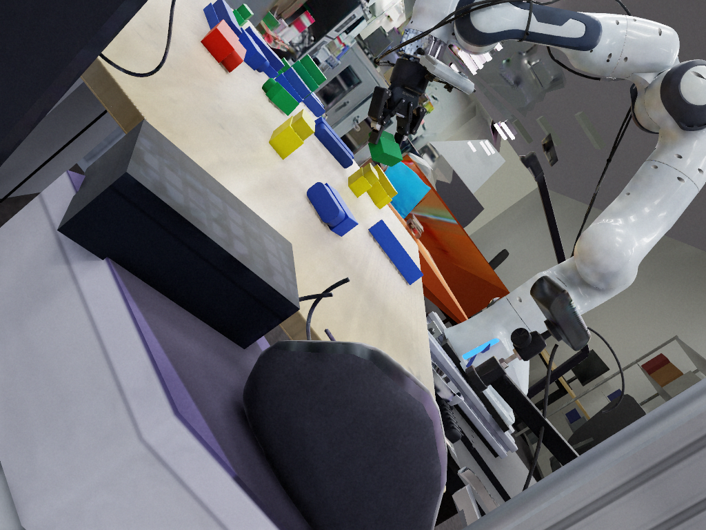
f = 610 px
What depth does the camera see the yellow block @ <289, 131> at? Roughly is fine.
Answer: 84 cm
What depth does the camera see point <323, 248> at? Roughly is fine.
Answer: 73 cm
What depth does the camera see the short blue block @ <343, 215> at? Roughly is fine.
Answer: 82 cm
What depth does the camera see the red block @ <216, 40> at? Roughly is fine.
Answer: 87 cm
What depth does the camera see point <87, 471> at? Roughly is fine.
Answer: 29 cm
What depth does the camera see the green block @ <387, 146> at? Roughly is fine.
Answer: 120 cm
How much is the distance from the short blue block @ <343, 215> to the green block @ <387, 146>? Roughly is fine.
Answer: 43 cm
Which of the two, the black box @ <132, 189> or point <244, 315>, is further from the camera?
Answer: point <244, 315>
